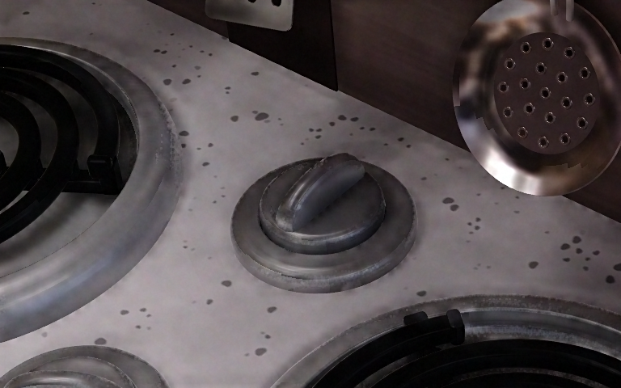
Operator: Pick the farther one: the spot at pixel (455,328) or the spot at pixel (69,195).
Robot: The spot at pixel (69,195)
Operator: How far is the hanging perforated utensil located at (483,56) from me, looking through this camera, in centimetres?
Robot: Around 41.2 cm
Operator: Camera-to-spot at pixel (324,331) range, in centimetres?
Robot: Around 41.1 cm
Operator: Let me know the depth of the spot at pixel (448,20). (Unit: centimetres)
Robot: Around 43.5 cm
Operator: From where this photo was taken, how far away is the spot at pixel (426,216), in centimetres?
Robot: Around 44.2 cm
